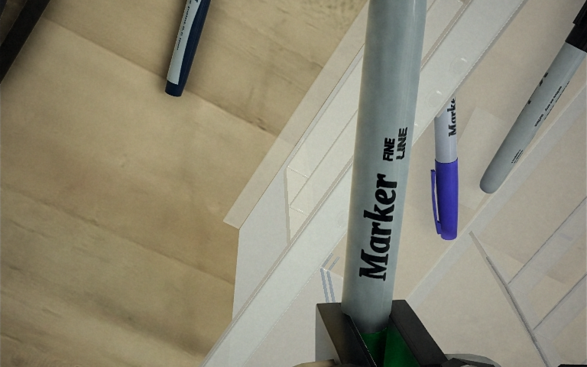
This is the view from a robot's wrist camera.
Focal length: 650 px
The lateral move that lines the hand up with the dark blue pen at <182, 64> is 5.2 centimeters left.
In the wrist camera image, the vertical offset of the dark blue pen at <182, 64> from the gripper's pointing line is 6.6 centimeters up.
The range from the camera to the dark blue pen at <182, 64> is 30.5 centimeters.
